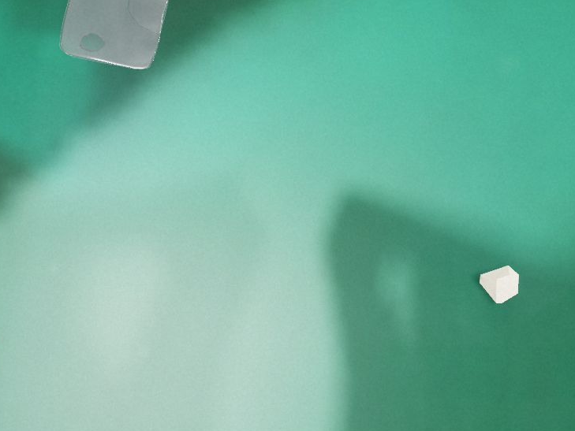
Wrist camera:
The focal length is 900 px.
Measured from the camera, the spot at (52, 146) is 7.7 in away.
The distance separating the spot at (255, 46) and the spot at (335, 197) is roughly 1.4 in.
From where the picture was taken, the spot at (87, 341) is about 7.6 in away.
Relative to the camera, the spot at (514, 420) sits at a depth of 7.0 in.
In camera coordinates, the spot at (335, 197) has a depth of 7.3 in.
